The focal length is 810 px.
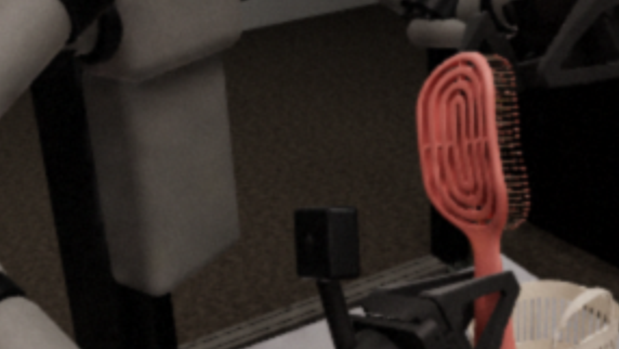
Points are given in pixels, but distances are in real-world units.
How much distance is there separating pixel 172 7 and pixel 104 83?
4.66 inches

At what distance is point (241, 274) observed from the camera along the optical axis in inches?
97.85

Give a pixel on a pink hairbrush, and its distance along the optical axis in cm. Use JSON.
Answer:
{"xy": [457, 146], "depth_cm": 53.5}

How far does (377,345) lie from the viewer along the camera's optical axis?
1.571 ft

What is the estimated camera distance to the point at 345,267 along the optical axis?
46.5 centimetres

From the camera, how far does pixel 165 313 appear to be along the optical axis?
3.889ft

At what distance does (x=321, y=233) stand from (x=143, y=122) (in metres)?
0.50

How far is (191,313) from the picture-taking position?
7.581ft

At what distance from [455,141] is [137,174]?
497mm

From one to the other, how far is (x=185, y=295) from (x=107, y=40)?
5.380 ft

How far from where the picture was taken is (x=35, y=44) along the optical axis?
658mm

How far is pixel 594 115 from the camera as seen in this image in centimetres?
215.7

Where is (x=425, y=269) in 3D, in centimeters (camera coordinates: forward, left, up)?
(236.8, -33.1, -26.9)

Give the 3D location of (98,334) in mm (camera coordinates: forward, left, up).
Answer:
(1160, 294, -221)

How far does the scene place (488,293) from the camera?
0.51m
